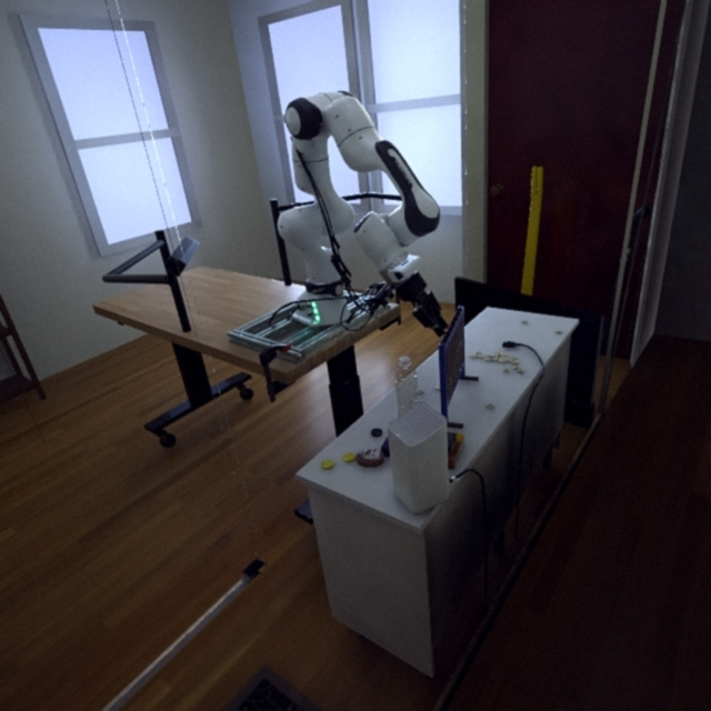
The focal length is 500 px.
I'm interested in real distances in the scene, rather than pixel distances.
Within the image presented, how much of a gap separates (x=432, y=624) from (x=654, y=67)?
202.2cm

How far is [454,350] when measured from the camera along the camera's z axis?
1.437 m

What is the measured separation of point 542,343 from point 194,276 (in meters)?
1.698

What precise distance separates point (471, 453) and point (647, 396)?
1.715 meters

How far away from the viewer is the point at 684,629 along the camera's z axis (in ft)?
4.774

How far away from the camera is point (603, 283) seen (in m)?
2.770

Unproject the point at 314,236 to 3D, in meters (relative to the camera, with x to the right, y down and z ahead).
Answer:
(-0.127, -0.374, 1.575)

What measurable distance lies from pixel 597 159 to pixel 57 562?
3038mm

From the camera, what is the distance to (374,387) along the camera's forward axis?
289.0cm

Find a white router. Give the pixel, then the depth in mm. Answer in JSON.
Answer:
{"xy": [411, 466], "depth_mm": 1035}

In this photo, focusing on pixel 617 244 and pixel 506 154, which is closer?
pixel 617 244

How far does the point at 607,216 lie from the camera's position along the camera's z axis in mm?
2620

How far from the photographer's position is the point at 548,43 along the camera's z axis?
2.471m

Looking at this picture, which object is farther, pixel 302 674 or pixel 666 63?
pixel 666 63

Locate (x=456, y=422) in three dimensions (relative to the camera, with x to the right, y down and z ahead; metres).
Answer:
(0.279, 0.186, 1.393)

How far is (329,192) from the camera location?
1532mm

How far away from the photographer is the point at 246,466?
7.748ft
